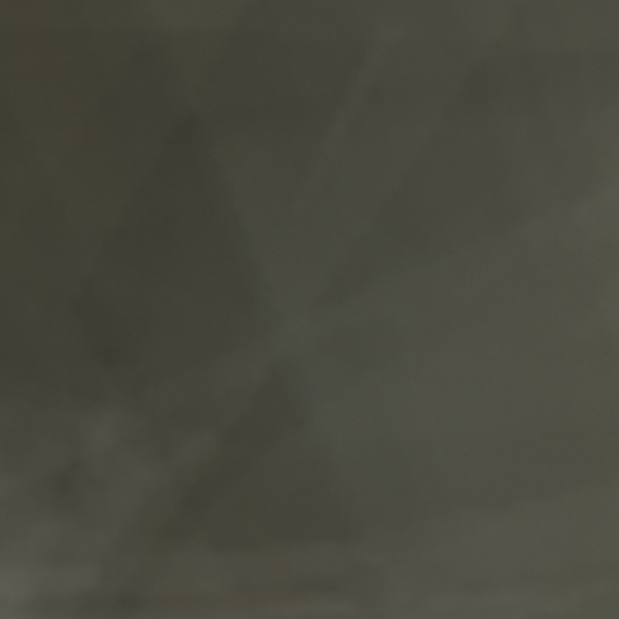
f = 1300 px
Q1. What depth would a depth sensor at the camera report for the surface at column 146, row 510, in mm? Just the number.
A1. 408

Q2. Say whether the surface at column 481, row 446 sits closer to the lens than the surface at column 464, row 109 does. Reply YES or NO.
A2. NO.

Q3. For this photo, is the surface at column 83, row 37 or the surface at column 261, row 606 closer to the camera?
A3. surface at column 83, row 37

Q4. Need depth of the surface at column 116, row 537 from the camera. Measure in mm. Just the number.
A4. 417

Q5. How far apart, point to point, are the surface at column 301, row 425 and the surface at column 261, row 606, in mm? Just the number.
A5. 82

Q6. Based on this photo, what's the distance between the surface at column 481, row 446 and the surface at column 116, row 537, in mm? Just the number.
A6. 124

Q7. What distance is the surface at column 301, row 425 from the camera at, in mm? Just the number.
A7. 378

